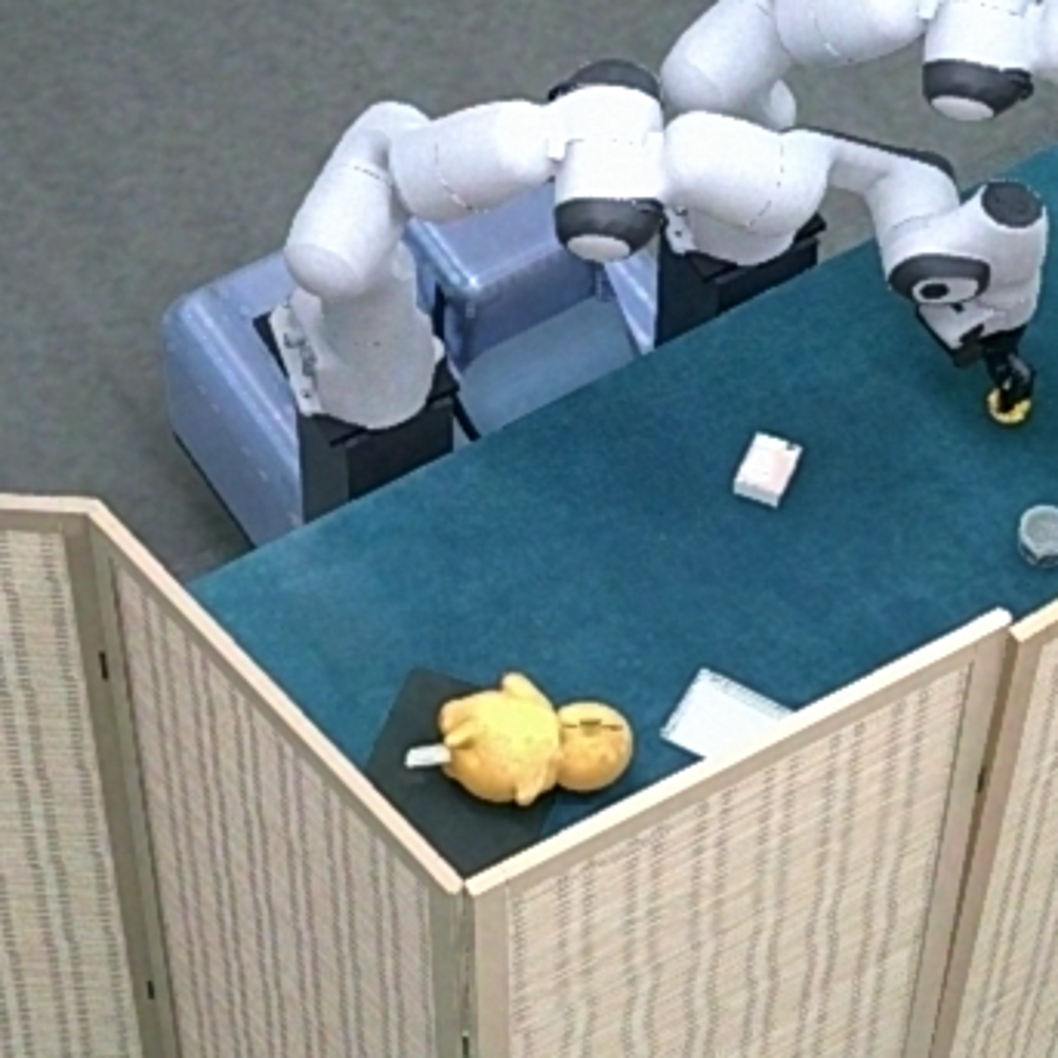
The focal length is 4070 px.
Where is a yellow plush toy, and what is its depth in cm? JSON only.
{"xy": [479, 741], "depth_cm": 436.8}
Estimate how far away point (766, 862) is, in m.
3.524
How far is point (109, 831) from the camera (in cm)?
392.9
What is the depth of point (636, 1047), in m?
3.662
